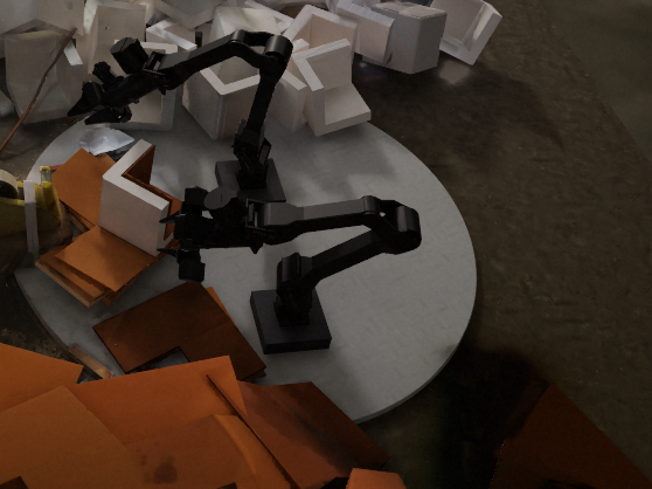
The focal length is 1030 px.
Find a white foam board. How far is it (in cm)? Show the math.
Position in the image: (138, 213)
Edge pixels: (118, 160), (145, 251)
Size in pixels = sqrt((145 - 118)^2 + (251 - 160)^2) = 95 px
Real size ≈ 20.4 cm
Distance from the camera = focal length * real size / size in pixels = 1030 * 20.4 / 95 = 221.2 cm
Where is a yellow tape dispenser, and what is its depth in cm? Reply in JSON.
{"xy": [6, 233], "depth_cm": 215.5}
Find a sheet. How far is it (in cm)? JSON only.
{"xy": [583, 448], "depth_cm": 205.2}
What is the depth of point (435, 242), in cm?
238.4
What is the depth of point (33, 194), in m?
2.129
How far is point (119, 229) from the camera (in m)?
2.222
